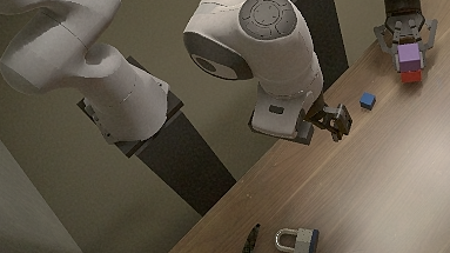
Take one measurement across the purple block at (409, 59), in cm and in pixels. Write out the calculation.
True size: about 5.7 cm
Opposite edges: (407, 43), (411, 71)
Size in pixels = sqrt((411 - 407)^2 + (71 - 43)^2) = 28 px
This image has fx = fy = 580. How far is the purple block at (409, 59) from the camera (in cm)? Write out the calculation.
Distance from the camera = focal length * true size / size in pixels = 580 * 5.7 / 28 = 118.1 cm
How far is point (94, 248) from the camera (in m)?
2.147
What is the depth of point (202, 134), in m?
2.300
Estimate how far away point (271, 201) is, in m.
1.178
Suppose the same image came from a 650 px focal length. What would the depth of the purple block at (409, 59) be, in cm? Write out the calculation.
Distance from the camera = focal length * true size / size in pixels = 650 * 5.7 / 28 = 132.3 cm
